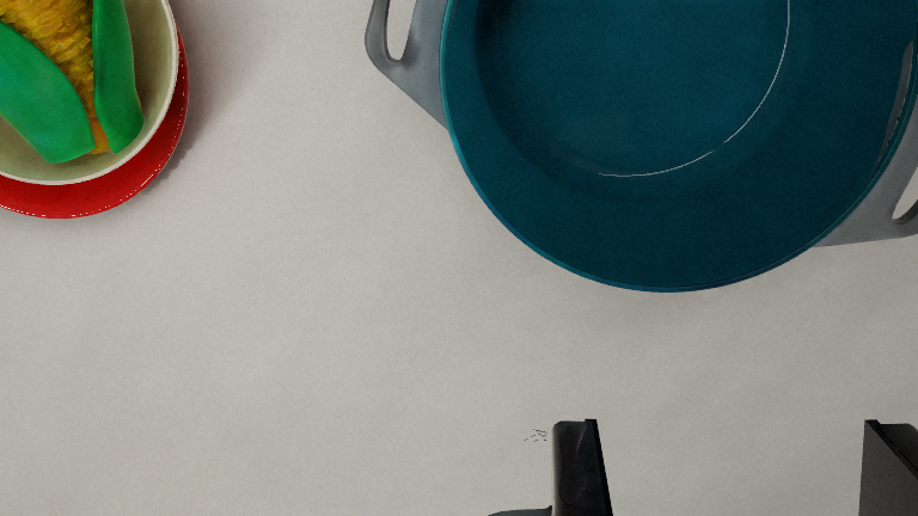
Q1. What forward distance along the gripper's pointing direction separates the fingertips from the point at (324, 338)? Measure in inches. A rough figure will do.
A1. Around 7 in

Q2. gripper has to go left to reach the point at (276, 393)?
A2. Yes

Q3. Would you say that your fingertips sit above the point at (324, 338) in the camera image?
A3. No

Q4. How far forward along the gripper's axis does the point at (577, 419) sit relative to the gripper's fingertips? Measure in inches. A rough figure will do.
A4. Around 7 in

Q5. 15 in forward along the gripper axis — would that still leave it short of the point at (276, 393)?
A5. No

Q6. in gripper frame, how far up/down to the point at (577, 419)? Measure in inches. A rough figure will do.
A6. 3 in down

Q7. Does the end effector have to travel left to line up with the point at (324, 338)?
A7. Yes

